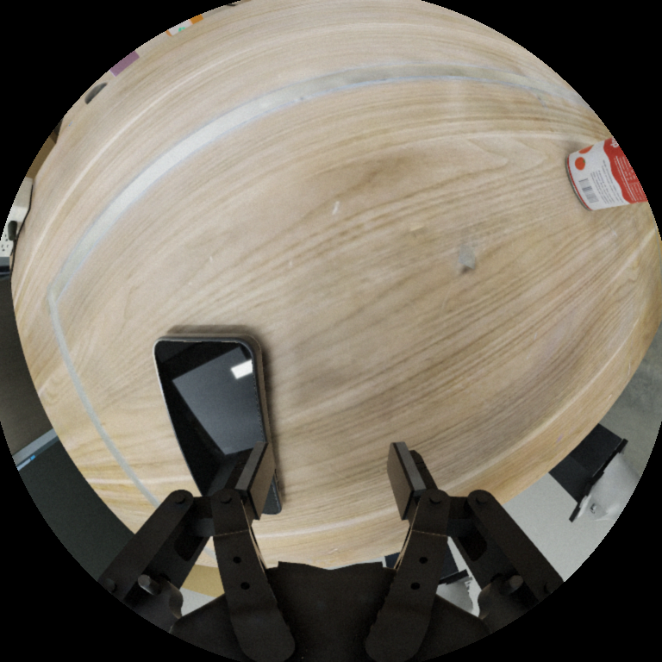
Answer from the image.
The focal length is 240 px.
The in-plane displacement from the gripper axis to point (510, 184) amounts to 5.5 inches right and 6.9 inches up.
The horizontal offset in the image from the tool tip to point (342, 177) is 0.3 inches right.
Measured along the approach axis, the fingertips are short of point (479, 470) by 1.7 inches.
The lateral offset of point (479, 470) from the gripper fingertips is 5.6 inches right.
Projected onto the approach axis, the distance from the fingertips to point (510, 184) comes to 1.6 inches.
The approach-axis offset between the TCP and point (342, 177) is 1.6 inches.
